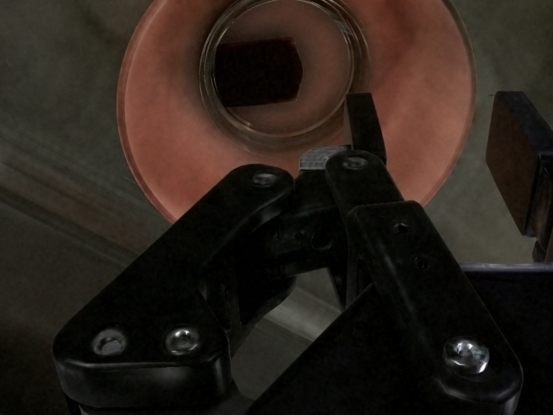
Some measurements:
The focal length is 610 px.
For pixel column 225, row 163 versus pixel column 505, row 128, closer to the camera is pixel column 505, row 128.
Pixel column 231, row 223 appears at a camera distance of eleven centimetres.
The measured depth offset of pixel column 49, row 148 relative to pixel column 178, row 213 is five centimetres.
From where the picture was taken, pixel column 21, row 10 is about twenty-nine centimetres away.
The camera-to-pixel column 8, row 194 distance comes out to thirty-one centimetres.
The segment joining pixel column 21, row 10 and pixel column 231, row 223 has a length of twenty-four centimetres.
